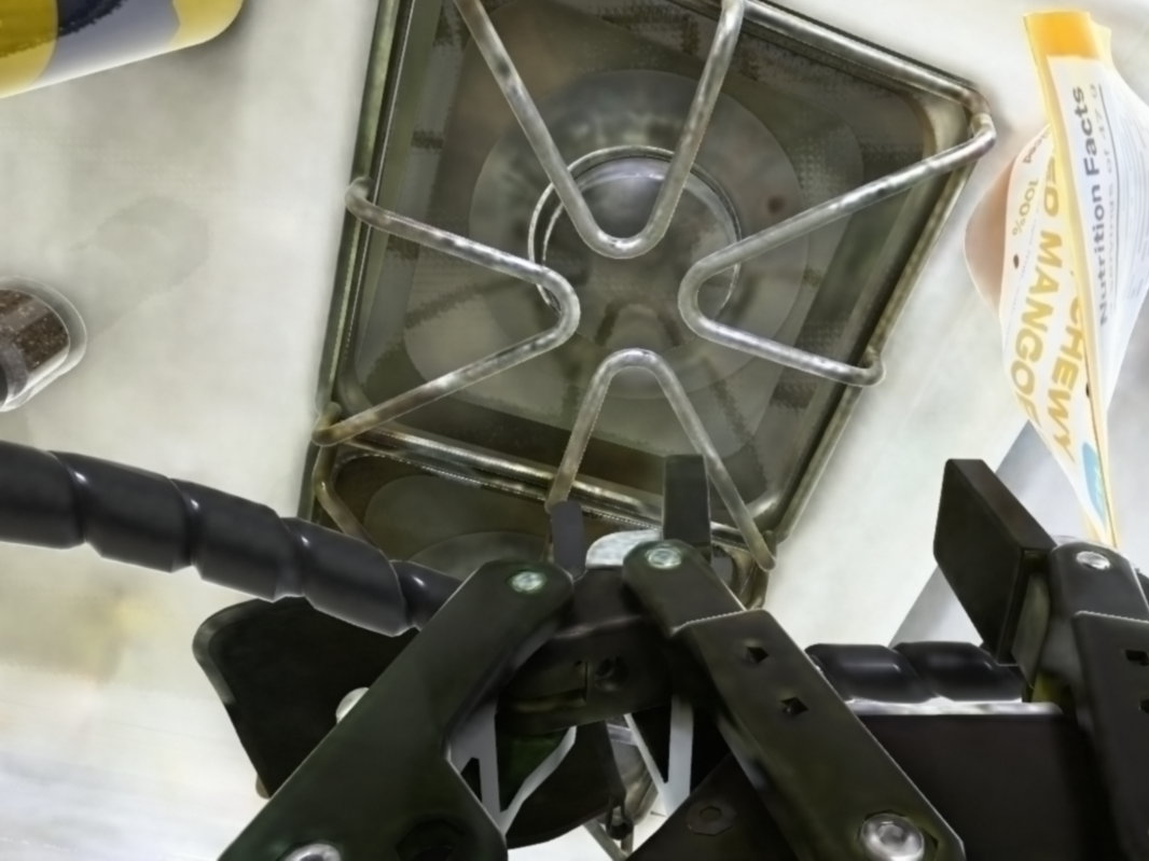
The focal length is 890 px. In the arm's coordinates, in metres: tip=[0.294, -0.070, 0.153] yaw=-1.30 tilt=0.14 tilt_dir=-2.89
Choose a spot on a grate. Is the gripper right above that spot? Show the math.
Grate: at (680, 167)
Going straight down, the gripper lands at: (728, 197)
Gap right in the image ≈ -0.021 m
Gap up in the image ≈ 0.024 m
Image right, in the arm's axes = (cos(yaw), sin(yaw)) = (cos(-1.30), sin(-1.30)) = (0.267, -0.964)
Image up, in the arm's axes = (-sin(yaw), cos(yaw)) = (0.964, 0.267)
Move = gap right · image right + gap up · image up = -0.021 · (0.267, -0.964) + 0.024 · (0.964, 0.267) = (0.018, 0.027) m
Goal = tip + move = (0.294, -0.070) + (0.018, 0.027) = (0.312, -0.043) m
Distance to move = √(0.018² + 0.027²) = 0.032 m
Lined up (within 0.02 m)? 0.032 ≥ 0.02, so no
